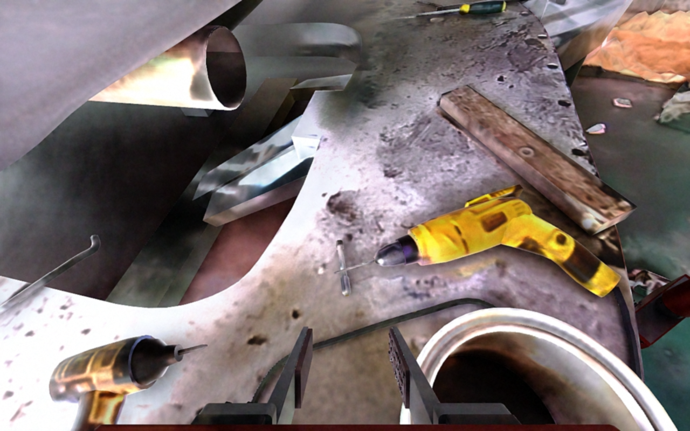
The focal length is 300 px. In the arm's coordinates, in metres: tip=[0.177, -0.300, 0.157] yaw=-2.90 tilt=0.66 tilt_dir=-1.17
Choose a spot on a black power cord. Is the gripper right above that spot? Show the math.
Black power cord: at (454, 303)
Where the gripper would land: (367, 383)
Gap right in the picture ≈ 0.115 m
Gap up in the picture ≈ 0.088 m
Picture right, in the arm's axes = (cos(yaw), sin(yaw)) = (cos(-2.90), sin(-2.90)) = (-0.971, -0.239)
Picture up, in the arm's axes = (-sin(yaw), cos(yaw)) = (0.239, -0.971)
Move = gap right × picture right + gap up × picture up = 0.115 × (-0.971, -0.239) + 0.088 × (0.239, -0.971) = (-0.091, -0.113) m
Target = tip + move = (0.177, -0.300) + (-0.091, -0.113) = (0.086, -0.413) m
Distance to move = √((-0.091)² + (-0.113)²) = 0.145 m
Lined up (within 0.02 m)? 0.145 ≥ 0.02, so no
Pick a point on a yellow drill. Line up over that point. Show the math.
Yellow drill: at (548, 241)
Where the gripper would land: (367, 383)
Gap right in the picture ≈ 0.240 m
Gap up in the picture ≈ 0.151 m
Picture right, in the arm's axes = (cos(yaw), sin(yaw)) = (cos(-2.90), sin(-2.90)) = (-0.971, -0.239)
Picture up, in the arm's axes = (-sin(yaw), cos(yaw)) = (0.239, -0.971)
Move = gap right × picture right + gap up × picture up = 0.240 × (-0.971, -0.239) + 0.151 × (0.239, -0.971) = (-0.197, -0.204) m
Target = tip + move = (0.177, -0.300) + (-0.197, -0.204) = (-0.020, -0.504) m
Distance to move = √((-0.197)² + (-0.204)²) = 0.284 m
Lined up already (within 0.02 m)? 0.284 ≥ 0.02, so no
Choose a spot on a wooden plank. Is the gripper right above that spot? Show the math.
Wooden plank: at (565, 179)
Where the gripper would land: (367, 383)
Gap right in the picture ≈ 0.311 m
Gap up in the picture ≈ 0.263 m
Picture right, in the arm's axes = (cos(yaw), sin(yaw)) = (cos(-2.90), sin(-2.90)) = (-0.971, -0.239)
Picture up, in the arm's axes = (-sin(yaw), cos(yaw)) = (0.239, -0.971)
Move = gap right × picture right + gap up × picture up = 0.311 × (-0.971, -0.239) + 0.263 × (0.239, -0.971) = (-0.239, -0.330) m
Target = tip + move = (0.177, -0.300) + (-0.239, -0.330) = (-0.062, -0.630) m
Distance to move = √((-0.239)² + (-0.330)²) = 0.407 m
Lined up (within 0.02 m)? 0.407 ≥ 0.02, so no
